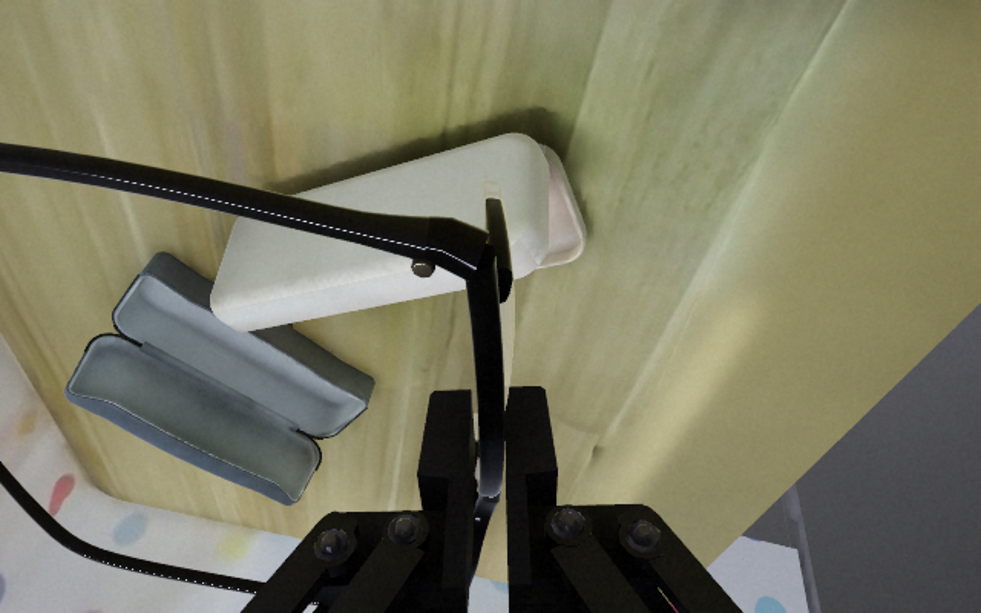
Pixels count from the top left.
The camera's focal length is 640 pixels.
the grey glasses case at (x=265, y=419) ahead of fingertips along the gripper's pointing direction (cm): 22.1
left or right from the gripper to the grey glasses case at (x=265, y=419): left
